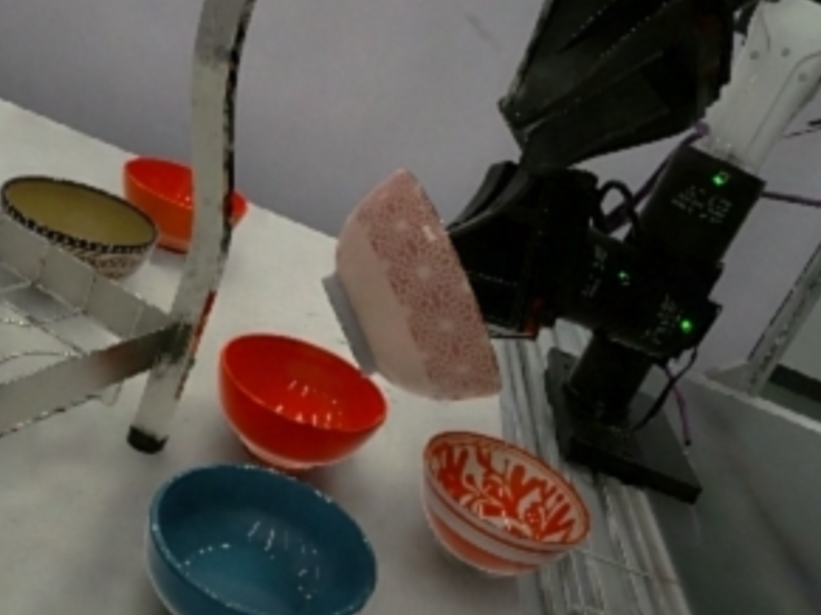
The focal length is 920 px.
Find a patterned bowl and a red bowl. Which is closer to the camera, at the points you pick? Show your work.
Patterned bowl: at (407, 272), depth ≈ 39.4 cm
Red bowl: at (311, 390), depth ≈ 64.4 cm
Depths: 39.4 < 64.4
Answer: patterned bowl
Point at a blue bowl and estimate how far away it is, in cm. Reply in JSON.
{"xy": [224, 551], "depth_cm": 49.3}
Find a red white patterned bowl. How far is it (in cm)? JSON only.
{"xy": [475, 528], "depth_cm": 53.4}
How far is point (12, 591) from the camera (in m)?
0.421
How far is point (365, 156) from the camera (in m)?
1.085
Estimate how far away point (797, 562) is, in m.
0.791
